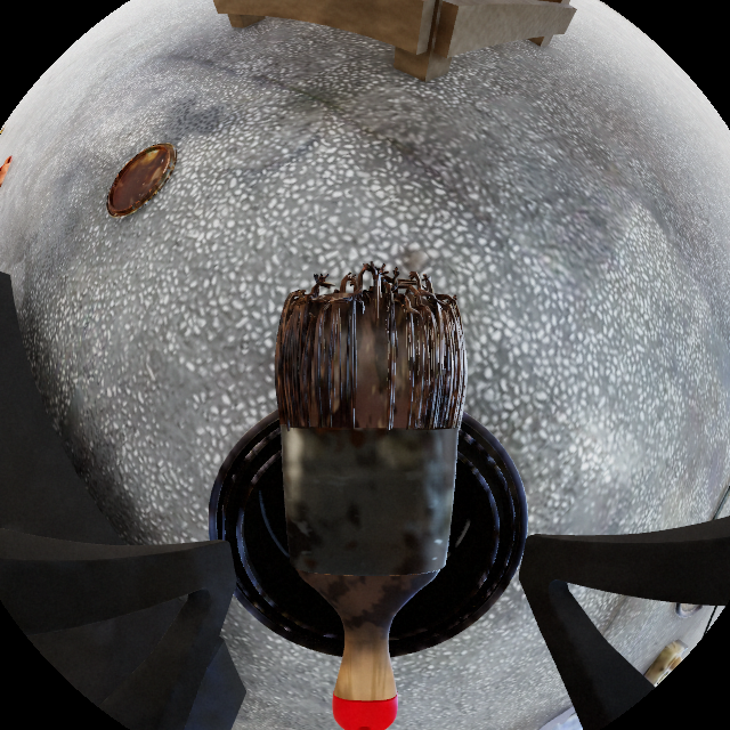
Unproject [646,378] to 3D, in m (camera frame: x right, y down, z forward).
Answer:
(0.282, 0.013, 0.206)

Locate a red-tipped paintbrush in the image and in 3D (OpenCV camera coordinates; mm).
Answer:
(389, 394), at (6, 7, 67)

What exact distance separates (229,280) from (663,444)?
1.496ft

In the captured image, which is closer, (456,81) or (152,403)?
(152,403)

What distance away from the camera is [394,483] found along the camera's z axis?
68mm

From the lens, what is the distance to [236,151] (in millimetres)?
224

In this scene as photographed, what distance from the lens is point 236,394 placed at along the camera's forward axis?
207mm

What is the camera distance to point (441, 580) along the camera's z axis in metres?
0.11

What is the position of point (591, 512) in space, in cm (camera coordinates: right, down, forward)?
(21.0, 13.7, 19.7)

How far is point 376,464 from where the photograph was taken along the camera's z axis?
0.224 ft

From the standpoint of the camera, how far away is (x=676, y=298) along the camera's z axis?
8.37 inches

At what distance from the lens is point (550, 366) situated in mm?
207

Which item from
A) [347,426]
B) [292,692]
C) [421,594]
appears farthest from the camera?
[292,692]

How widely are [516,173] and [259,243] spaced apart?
24.4 cm

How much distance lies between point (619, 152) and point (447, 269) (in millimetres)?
367

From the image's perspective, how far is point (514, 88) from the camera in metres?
0.23

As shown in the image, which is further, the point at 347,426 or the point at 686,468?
the point at 686,468

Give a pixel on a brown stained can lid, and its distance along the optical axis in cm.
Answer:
(131, 185), 22.3 cm

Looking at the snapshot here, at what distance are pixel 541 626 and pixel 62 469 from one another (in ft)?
1.01
